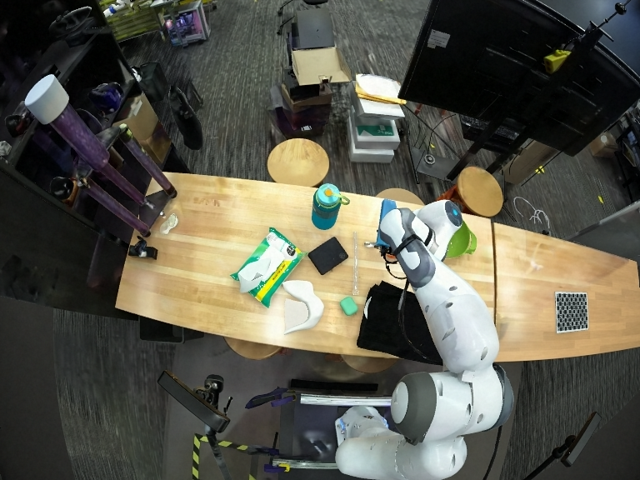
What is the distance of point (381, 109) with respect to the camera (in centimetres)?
184.5

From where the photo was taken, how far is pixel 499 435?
1.140 ft

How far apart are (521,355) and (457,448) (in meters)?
0.881

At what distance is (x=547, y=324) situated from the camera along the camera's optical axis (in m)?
0.971

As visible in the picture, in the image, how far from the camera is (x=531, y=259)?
106.4cm

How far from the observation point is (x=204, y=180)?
3.547 ft

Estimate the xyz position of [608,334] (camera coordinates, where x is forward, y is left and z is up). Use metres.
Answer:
(0.955, -1.641, -0.537)

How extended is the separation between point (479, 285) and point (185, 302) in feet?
3.703

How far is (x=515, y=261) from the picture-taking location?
1.057m

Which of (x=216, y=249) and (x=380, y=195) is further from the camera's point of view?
(x=380, y=195)

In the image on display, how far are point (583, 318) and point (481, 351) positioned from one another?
51.73 inches

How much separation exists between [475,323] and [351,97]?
7.215 ft

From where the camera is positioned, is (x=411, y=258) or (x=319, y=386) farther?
(x=319, y=386)

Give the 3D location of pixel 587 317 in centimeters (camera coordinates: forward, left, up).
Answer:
(98.2, -140.0, -40.3)

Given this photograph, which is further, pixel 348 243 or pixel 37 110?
pixel 348 243

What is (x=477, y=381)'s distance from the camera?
35.1 centimetres

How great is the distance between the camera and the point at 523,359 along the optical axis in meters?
0.921
